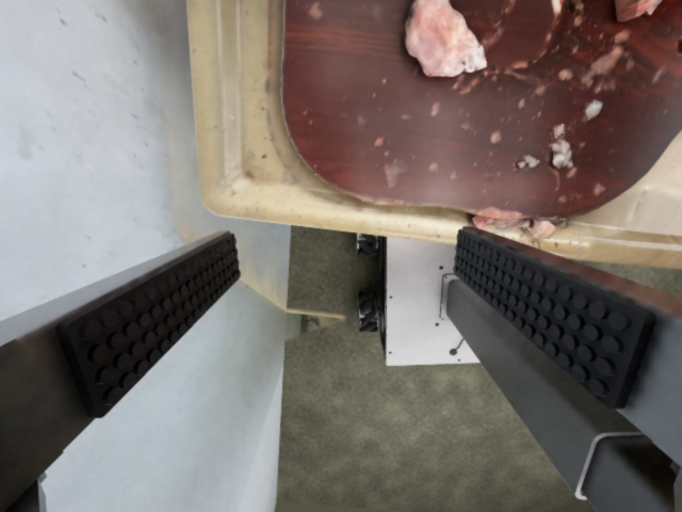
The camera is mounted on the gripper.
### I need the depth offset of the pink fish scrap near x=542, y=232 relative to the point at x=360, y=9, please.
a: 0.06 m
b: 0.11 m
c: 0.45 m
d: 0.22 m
a

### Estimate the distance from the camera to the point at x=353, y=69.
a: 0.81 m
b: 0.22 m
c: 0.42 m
b

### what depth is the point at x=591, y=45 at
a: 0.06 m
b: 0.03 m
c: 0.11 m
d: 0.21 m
d

